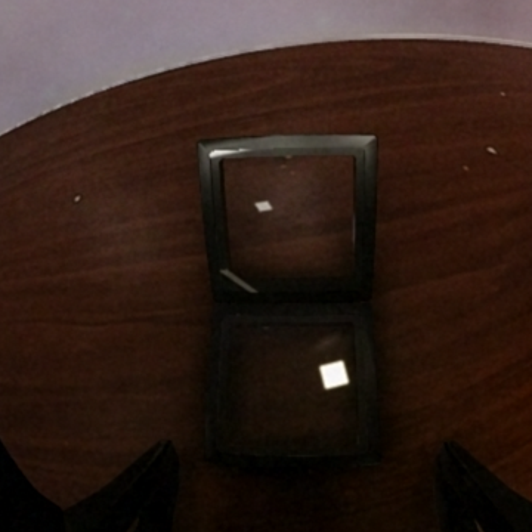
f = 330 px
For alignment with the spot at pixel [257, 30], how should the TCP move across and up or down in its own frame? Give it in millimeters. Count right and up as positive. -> [-51, 206]
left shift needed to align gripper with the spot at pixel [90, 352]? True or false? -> True
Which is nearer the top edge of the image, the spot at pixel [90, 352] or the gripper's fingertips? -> The spot at pixel [90, 352]
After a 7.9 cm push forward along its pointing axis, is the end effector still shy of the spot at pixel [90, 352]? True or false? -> False
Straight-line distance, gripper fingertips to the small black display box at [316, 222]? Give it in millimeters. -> 89
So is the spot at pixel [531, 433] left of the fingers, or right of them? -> right
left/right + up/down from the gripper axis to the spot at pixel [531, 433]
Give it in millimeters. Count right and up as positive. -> [104, -21]
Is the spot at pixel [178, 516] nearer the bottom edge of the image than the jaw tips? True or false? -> True
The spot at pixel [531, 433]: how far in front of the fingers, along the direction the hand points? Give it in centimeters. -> 1.2
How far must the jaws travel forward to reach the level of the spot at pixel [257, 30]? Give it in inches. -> 10.6
